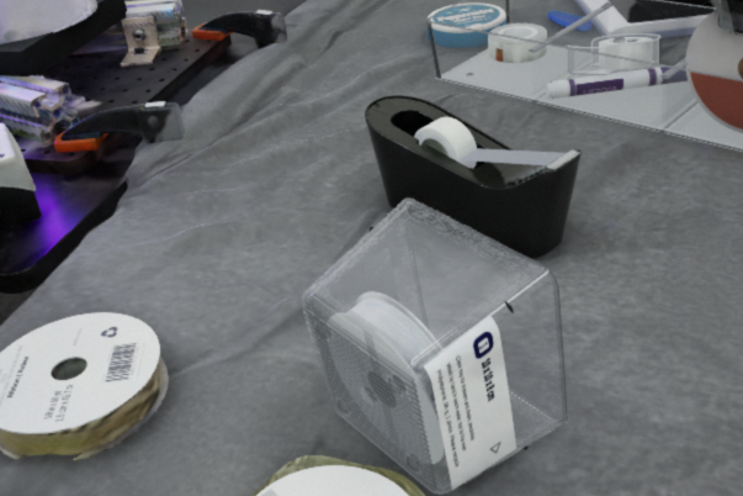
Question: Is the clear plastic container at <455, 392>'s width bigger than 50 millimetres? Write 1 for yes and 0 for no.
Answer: 1

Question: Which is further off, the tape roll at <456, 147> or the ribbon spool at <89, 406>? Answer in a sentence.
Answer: The farther one is the tape roll.

